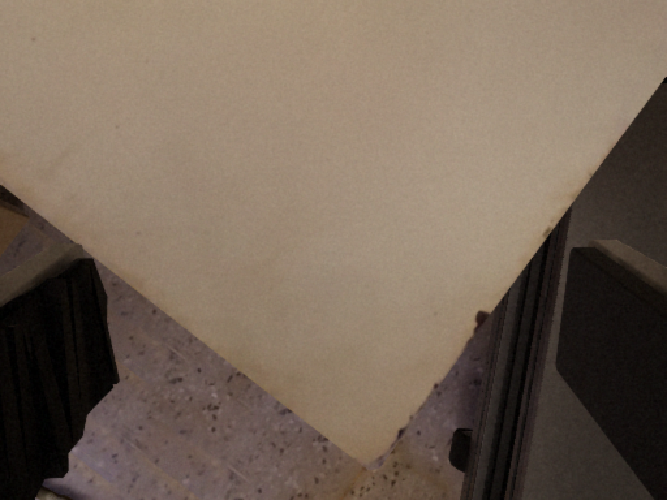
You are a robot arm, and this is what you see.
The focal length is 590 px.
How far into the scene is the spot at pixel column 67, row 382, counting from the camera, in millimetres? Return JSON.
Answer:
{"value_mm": 67}
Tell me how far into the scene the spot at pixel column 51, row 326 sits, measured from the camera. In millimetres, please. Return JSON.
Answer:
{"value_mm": 66}
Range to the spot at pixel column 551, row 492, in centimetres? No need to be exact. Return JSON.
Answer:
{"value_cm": 48}
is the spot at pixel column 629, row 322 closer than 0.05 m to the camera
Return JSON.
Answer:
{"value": false}
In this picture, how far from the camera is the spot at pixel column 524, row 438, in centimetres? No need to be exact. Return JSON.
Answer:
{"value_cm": 50}
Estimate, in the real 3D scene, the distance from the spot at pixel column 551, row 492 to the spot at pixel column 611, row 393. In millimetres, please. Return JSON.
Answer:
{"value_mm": 469}
